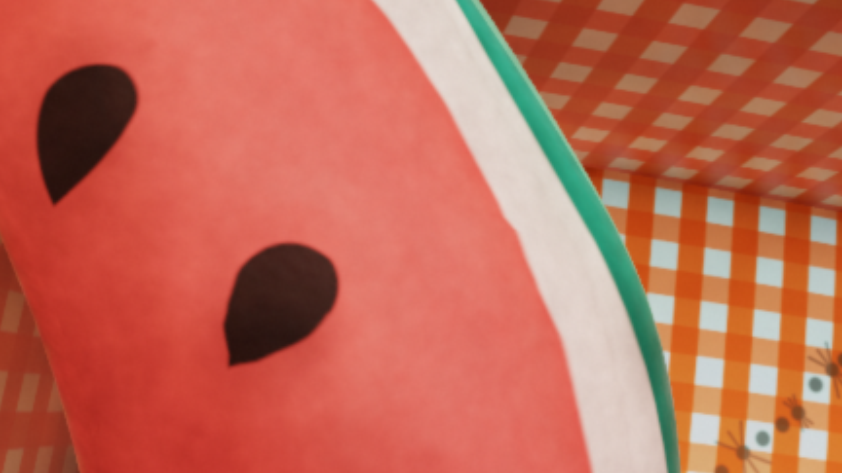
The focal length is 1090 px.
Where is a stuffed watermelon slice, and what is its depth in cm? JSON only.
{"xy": [367, 372], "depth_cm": 8.0}
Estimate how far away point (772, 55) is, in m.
0.158
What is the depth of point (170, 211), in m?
0.080
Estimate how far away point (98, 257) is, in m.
0.080
